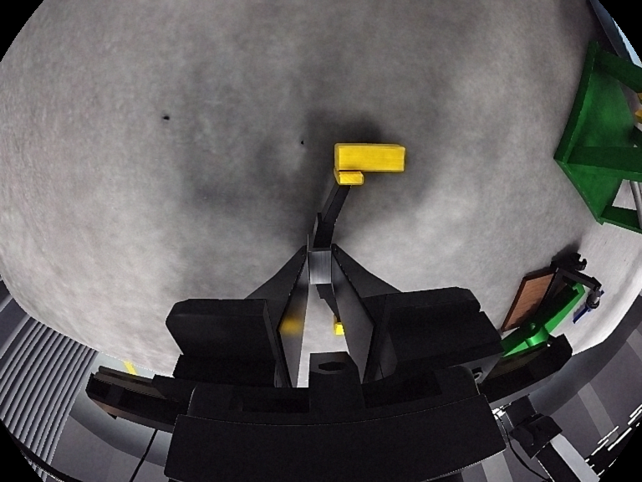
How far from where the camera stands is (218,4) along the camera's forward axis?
0.244 feet

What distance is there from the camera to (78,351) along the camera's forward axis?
0.812m

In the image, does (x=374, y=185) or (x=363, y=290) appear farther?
(x=374, y=185)

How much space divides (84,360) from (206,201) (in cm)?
161.8

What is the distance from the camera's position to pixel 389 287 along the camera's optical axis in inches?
3.35

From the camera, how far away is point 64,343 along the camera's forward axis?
710 millimetres

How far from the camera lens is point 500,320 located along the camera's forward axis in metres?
0.196

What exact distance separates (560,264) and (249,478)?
265 mm

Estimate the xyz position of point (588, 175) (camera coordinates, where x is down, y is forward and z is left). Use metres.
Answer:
(-0.051, 0.113, -0.209)

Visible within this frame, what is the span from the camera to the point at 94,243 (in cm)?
13.1

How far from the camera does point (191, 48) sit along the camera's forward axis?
0.084 metres

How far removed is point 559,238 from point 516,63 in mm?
155

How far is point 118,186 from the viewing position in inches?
4.48

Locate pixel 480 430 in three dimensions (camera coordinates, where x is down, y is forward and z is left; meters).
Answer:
(0.030, 0.026, -0.025)

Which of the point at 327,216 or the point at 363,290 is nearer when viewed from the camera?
the point at 363,290

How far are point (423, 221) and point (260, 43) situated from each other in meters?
0.127

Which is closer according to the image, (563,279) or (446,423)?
(446,423)
